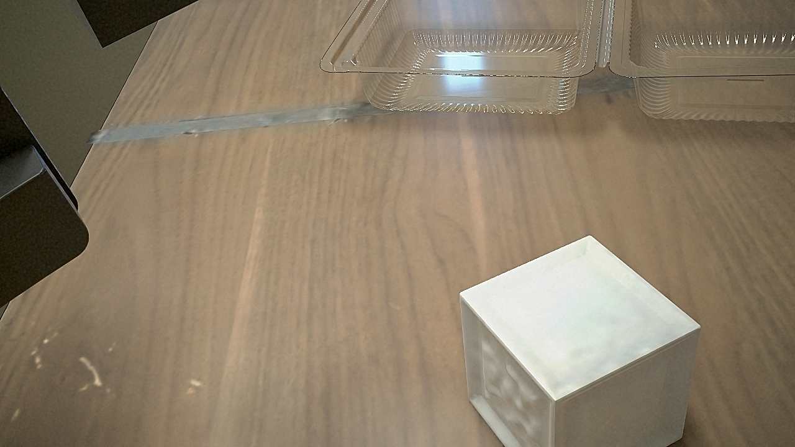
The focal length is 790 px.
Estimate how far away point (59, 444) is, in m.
0.29
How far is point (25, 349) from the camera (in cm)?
33.5
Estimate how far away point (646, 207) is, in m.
0.36
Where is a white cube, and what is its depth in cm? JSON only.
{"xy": [586, 373], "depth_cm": 22.4}
